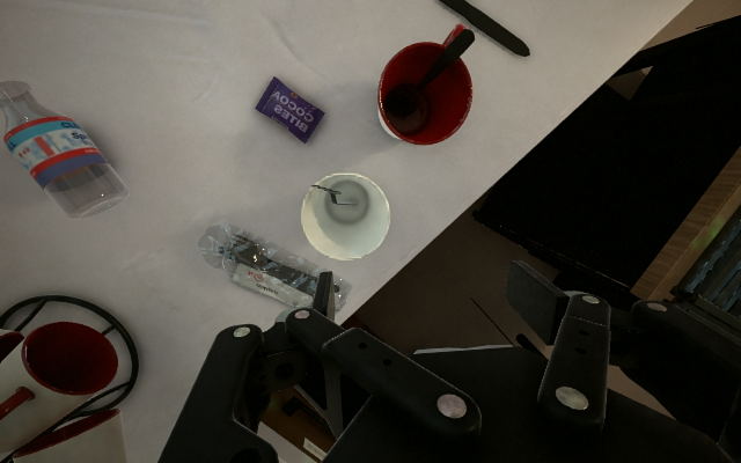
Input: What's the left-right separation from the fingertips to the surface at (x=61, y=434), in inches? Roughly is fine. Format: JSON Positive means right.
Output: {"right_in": -14}
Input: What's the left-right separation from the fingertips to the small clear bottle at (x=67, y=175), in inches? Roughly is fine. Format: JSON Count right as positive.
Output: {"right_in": -13}
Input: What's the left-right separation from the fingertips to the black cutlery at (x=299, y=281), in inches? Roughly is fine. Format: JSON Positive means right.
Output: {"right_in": -4}
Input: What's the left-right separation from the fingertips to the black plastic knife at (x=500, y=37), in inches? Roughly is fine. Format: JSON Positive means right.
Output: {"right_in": 6}
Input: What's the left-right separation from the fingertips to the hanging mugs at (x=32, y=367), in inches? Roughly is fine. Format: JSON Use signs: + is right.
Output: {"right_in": -14}
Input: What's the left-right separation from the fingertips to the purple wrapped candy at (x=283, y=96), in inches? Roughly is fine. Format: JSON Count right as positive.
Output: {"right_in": -4}
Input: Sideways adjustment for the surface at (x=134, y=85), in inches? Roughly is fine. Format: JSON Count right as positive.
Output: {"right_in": -11}
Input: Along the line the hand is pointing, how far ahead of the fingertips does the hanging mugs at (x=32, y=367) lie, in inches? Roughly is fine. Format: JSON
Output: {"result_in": 5}
